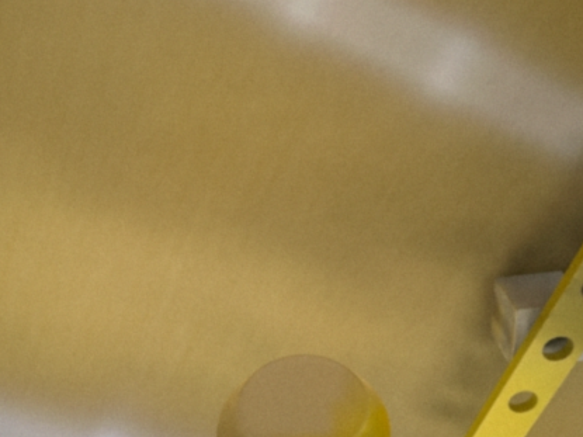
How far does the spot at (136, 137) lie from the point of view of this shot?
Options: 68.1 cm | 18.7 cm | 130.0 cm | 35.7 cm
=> 18.7 cm
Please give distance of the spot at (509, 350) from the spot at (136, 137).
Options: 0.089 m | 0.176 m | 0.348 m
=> 0.176 m
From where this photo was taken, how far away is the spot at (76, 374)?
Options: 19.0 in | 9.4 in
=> 9.4 in
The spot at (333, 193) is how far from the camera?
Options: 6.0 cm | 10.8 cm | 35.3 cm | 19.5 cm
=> 19.5 cm
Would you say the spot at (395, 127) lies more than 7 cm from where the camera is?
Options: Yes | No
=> Yes
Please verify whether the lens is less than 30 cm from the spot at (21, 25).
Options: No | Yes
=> Yes
